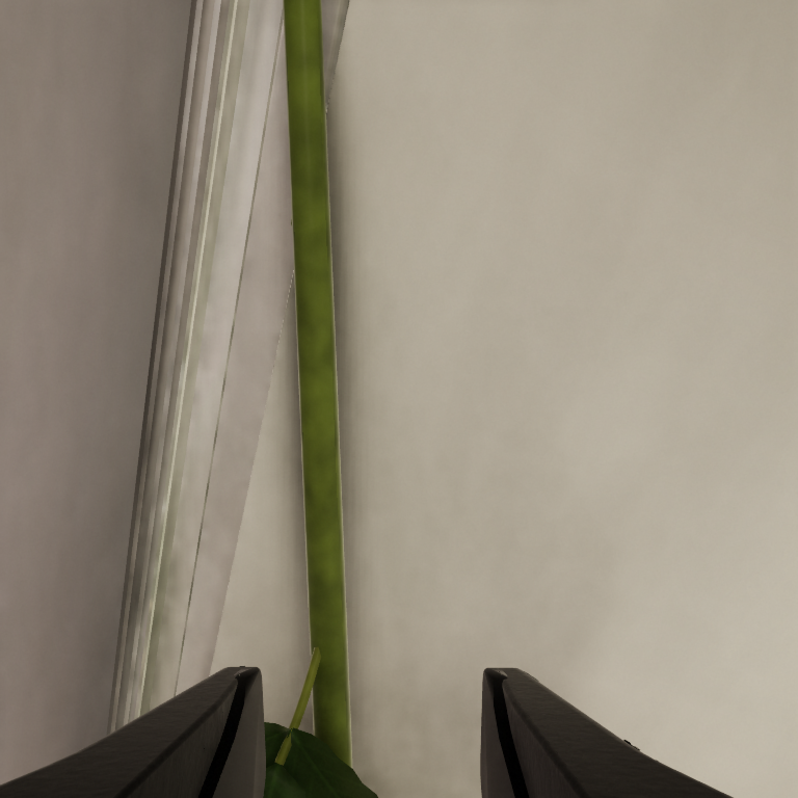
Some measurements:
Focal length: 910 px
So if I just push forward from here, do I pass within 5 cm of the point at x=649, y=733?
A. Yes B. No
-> B. No
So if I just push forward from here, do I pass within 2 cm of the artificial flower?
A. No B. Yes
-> A. No
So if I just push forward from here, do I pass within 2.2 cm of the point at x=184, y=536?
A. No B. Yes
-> A. No
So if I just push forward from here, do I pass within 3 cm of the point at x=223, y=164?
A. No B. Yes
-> A. No
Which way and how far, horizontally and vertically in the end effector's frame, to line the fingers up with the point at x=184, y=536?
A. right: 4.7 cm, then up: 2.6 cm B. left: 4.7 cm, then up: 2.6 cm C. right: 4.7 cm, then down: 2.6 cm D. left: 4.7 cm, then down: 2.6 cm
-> D. left: 4.7 cm, then down: 2.6 cm
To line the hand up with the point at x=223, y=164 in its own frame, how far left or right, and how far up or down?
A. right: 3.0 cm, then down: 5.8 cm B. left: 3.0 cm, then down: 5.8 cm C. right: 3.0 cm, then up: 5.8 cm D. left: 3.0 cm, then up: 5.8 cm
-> D. left: 3.0 cm, then up: 5.8 cm
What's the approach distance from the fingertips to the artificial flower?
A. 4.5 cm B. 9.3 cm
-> A. 4.5 cm
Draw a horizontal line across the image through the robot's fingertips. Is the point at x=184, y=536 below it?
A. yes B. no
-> B. no
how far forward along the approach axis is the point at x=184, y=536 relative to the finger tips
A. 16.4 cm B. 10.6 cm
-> B. 10.6 cm
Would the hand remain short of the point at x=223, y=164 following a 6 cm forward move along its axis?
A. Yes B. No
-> A. Yes
